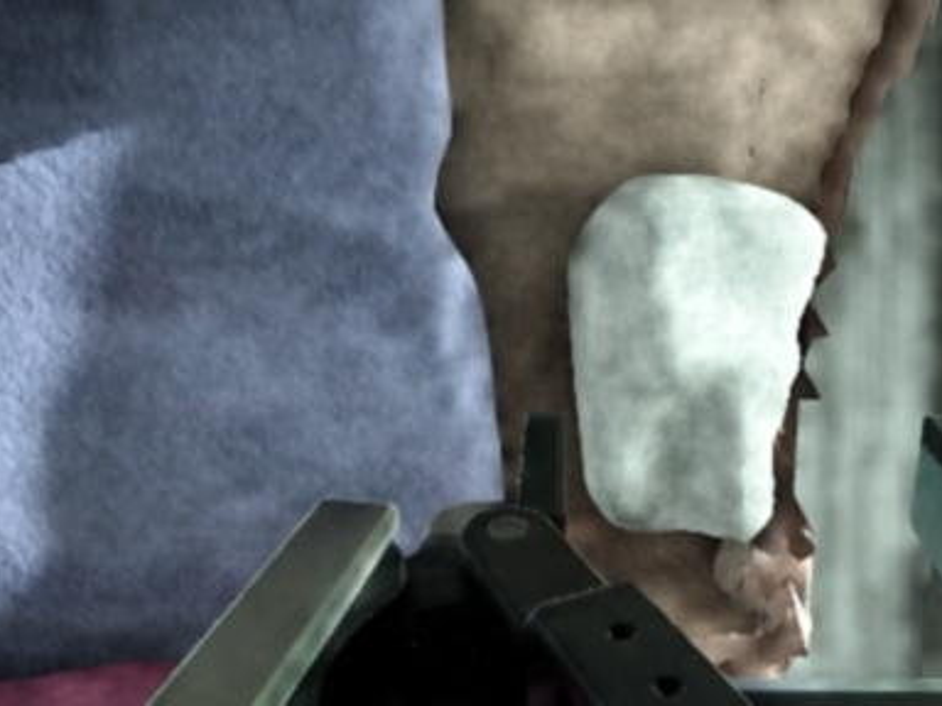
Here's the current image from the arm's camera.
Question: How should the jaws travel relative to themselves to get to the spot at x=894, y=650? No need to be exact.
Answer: 3 in to the right, 4 in down, 4 in forward

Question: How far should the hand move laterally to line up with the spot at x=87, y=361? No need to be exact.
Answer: 5 in to the left

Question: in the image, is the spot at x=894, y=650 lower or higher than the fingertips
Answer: lower

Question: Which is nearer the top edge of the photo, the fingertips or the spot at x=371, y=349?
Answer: the spot at x=371, y=349

